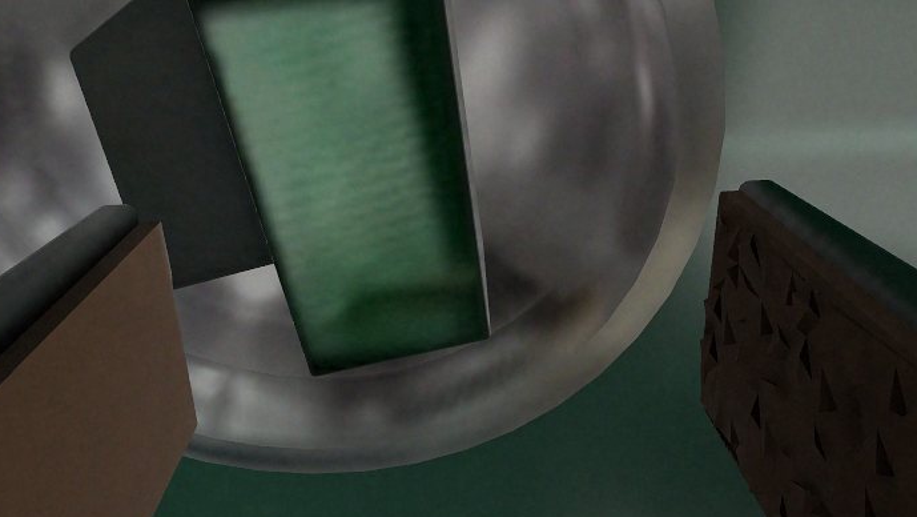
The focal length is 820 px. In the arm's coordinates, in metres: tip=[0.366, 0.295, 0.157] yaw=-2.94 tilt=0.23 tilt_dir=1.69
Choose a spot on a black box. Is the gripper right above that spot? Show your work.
Black box: at (353, 216)
Spot straight below the gripper: (444, 57)
Error right in the image: about -0.020 m
Error up in the image: about -0.034 m
Image right, in the arm's axes = (cos(yaw), sin(yaw)) = (cos(-2.94), sin(-2.94)) = (-0.980, -0.200)
Image up, in the arm's axes = (-sin(yaw), cos(yaw)) = (0.200, -0.980)
Move = error right * image right + error up * image up = -0.020 * (-0.980, -0.200) + (-0.034) * (0.200, -0.980) = (0.013, 0.037) m
Target = tip + move = (0.366, 0.295) + (0.013, 0.037) = (0.379, 0.332) m
Length of the move = sqrt(0.013^2 + 0.037^2) = 0.039 m
Lined up (within 0.02 m)? 0.039 >= 0.02, so no
